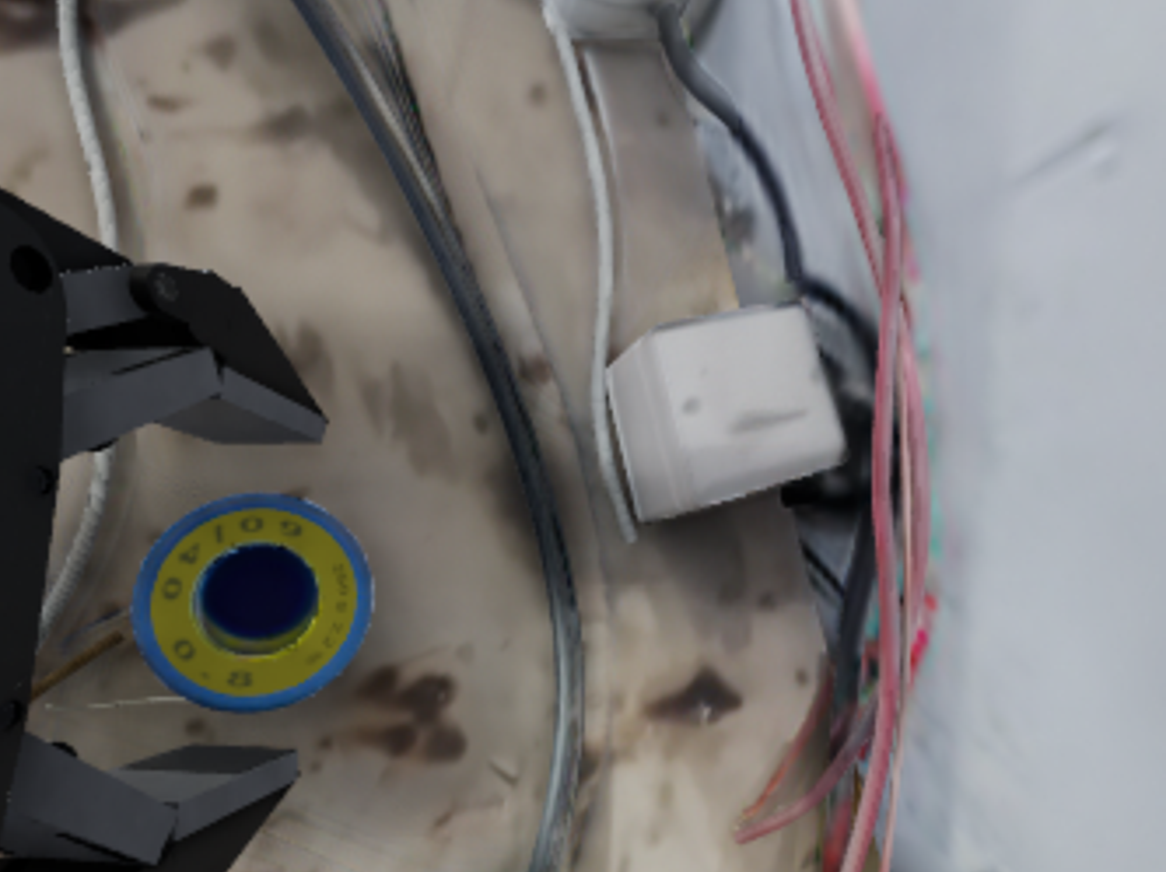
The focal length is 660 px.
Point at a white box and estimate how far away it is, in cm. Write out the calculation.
Position in the image: (744, 397)
Edges: (619, 434), (825, 372)
Size in pixels = √((825 - 619)² + (434 - 372)²) = 215 px
Physical size ≈ 6.9 cm
Distance from the camera = focal length · physical size / size in pixels = 660 · 6.9 / 215 = 21.2 cm
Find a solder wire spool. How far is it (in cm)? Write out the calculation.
Position in the image: (288, 611)
Edges: (252, 493), (252, 714)
Size in pixels = 714 - 493 = 221 px
Physical size ≈ 4.8 cm
Distance from the camera = focal length · physical size / size in pixels = 660 · 4.8 / 221 = 14.3 cm
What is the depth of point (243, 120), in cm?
20.0
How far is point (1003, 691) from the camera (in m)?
0.180
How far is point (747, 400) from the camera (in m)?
0.200
